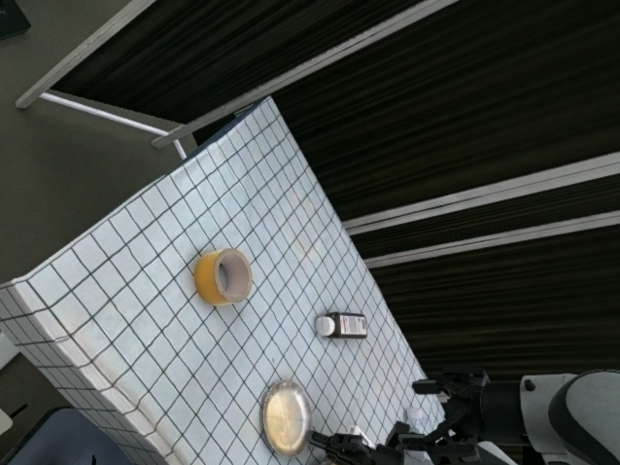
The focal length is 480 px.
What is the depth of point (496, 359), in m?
1.659
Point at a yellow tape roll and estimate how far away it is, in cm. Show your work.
Position in the image: (235, 292)
Edge pixels: (194, 283), (251, 271)
Size in the image = sqrt((251 - 194)**2 + (283 - 271)**2) = 58 px
Physical size ~ 10.8 cm
Depth = focal length * physical size / size in the image = 480 * 10.8 / 58 = 89.4 cm
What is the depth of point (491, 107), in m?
1.176
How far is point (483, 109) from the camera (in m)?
1.187
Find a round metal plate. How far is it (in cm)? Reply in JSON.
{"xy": [291, 421], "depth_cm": 93.4}
